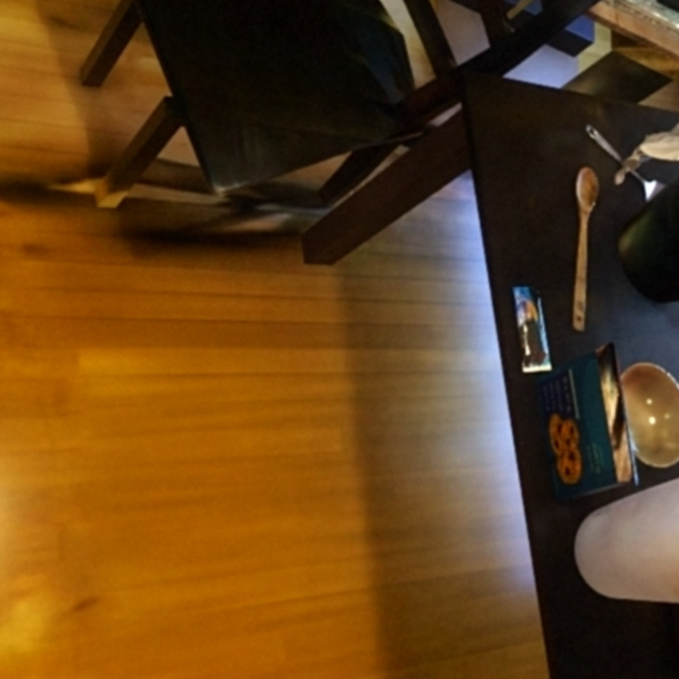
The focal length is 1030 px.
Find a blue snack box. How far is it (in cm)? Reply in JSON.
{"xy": [596, 424], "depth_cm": 147.1}
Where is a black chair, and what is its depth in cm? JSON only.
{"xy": [206, 3], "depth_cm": 181.7}
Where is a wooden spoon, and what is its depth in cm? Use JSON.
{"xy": [586, 187], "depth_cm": 177.9}
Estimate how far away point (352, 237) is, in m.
2.169
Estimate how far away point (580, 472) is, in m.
1.495
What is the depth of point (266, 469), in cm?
209.4
